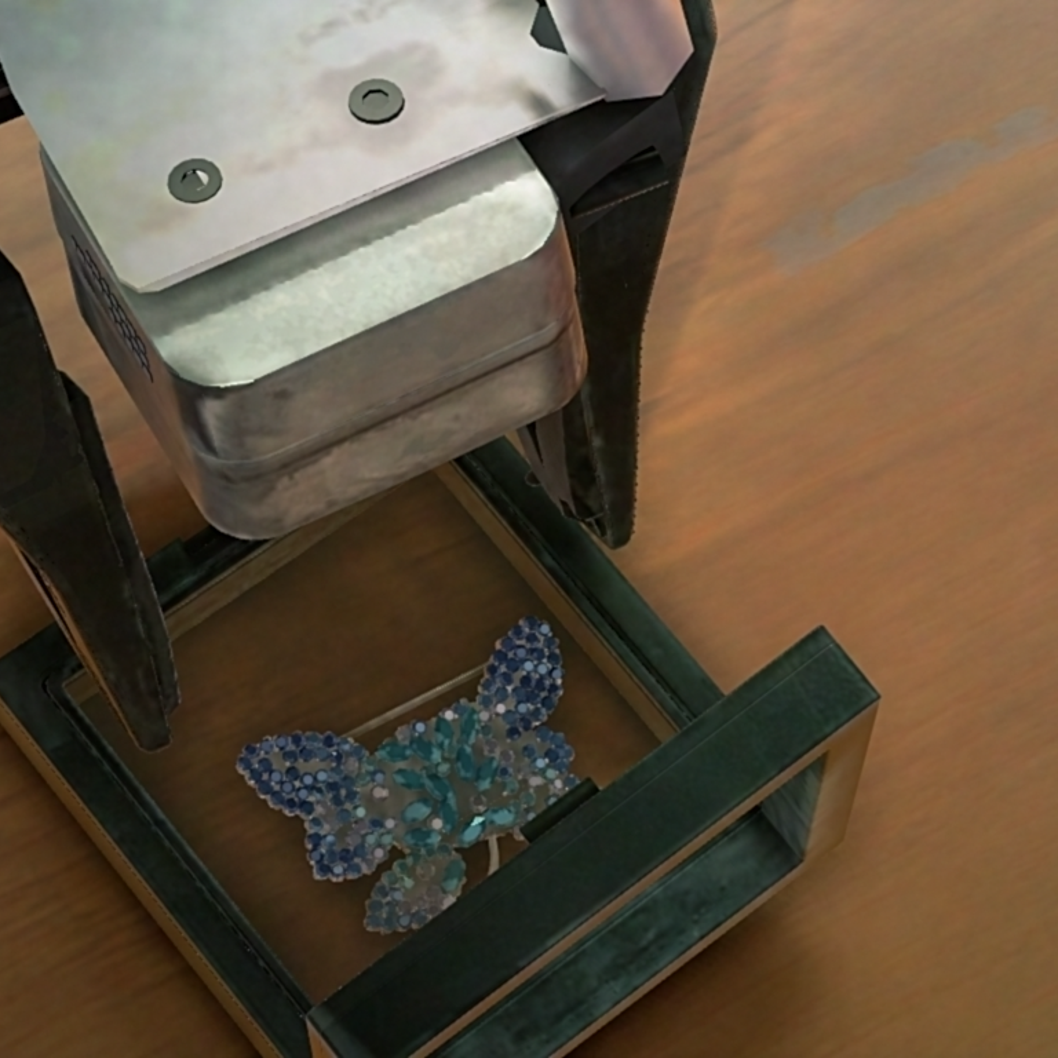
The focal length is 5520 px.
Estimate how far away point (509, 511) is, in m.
0.661
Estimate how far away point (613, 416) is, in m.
0.629
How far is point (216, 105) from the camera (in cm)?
53.6
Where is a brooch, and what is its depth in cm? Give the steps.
Pixel: (351, 818)
Edges: (301, 817), (557, 700)
Apparent size = sqrt((557 - 301)^2 + (817 - 700)^2) = 281 px
Physical size: about 3.3 cm
Depth = focal length * physical size / apparent size = 5520 * 3.3 / 281 = 64.8 cm
